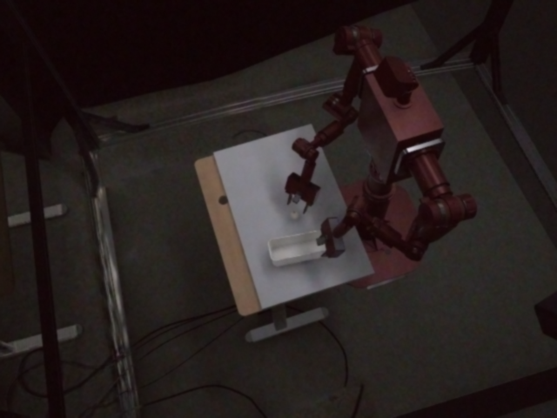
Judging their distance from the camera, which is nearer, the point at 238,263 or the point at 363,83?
the point at 363,83

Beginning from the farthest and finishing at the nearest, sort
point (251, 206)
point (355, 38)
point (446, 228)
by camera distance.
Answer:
1. point (251, 206)
2. point (355, 38)
3. point (446, 228)

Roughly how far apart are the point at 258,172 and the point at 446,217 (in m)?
1.05

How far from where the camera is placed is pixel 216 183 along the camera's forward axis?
2.49 m

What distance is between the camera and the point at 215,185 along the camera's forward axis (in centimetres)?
248.8

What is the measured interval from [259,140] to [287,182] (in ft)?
1.30

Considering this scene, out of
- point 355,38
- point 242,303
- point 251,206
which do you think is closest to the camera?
point 355,38

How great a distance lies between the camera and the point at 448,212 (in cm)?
165.9

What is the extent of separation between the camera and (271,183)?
8.067 feet

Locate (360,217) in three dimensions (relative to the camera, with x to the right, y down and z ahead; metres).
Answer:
(0.298, 0.030, 1.928)

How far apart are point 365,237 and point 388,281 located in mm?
256

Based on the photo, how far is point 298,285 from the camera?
2.24 metres

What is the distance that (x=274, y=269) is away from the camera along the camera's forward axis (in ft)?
7.47

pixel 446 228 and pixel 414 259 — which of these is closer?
pixel 446 228

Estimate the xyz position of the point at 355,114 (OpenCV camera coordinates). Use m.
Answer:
(0.325, -0.399, 2.251)

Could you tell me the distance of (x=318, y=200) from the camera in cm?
241.1

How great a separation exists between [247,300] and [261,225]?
0.34 meters

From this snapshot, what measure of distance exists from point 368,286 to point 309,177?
2.647 ft

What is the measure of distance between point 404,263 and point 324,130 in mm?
893

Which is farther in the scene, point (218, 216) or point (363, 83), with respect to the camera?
point (218, 216)

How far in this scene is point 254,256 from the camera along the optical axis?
7.569 ft

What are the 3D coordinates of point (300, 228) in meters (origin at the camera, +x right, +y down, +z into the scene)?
(0.098, 0.087, 2.355)

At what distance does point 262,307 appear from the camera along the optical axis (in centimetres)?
220.8
